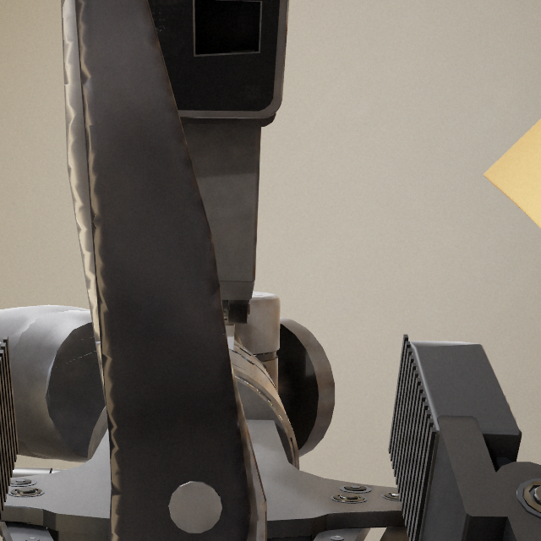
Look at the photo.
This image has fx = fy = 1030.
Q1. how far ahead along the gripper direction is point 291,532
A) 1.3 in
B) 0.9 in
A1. A) 1.3 in

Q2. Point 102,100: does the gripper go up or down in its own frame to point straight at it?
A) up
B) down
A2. A) up

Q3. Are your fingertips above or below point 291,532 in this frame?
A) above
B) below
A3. A) above

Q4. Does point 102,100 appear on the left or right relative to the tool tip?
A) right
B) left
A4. B) left

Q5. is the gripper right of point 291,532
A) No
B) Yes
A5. A) No

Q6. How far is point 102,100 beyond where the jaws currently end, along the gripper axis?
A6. 0.3 in

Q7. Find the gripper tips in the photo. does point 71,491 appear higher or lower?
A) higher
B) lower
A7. B) lower

